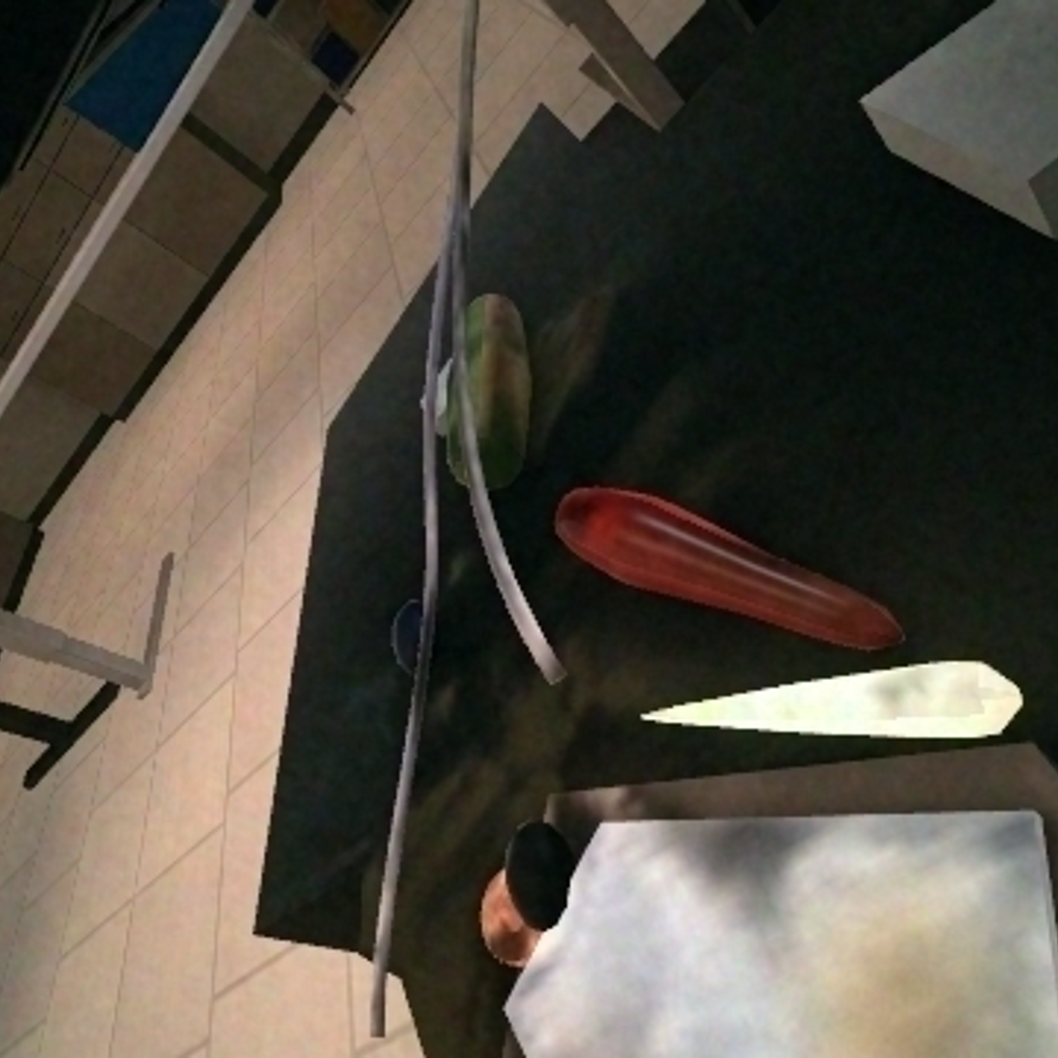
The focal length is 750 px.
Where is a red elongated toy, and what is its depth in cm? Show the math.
Position in the image: (609, 545)
Endpoints: (555, 511), (898, 626)
Apparent size = √((898 − 555)² + (626 − 511)²) = 362 px
Physical size ≈ 13.5 cm
Distance from the camera = focal length × physical size / apparent size = 750 × 13.5 / 362 = 28.0 cm
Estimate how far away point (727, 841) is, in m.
0.224
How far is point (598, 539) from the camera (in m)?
0.305
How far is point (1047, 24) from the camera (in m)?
0.258
